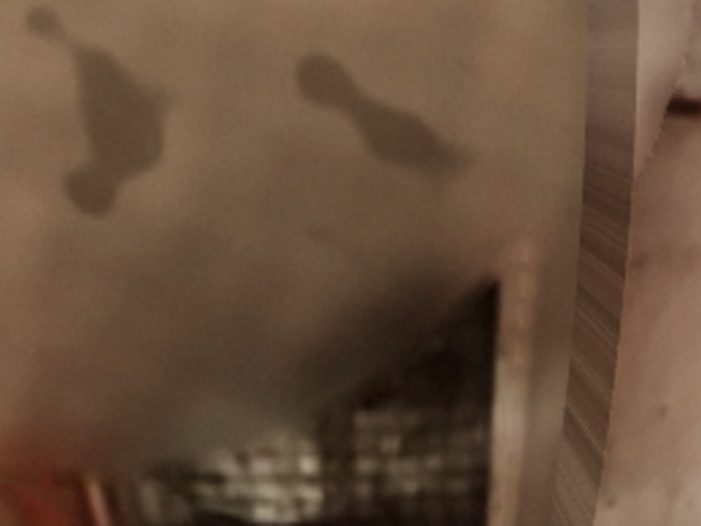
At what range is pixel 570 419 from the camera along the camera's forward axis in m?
0.086

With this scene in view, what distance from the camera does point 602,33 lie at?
74 mm

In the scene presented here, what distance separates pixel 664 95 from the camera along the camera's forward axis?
66mm

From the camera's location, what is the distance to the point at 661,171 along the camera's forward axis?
0.222ft

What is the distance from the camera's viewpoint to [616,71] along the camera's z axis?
7.1 cm

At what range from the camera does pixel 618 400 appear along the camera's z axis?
0.240 feet

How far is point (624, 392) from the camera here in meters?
0.073

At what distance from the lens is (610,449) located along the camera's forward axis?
0.074m
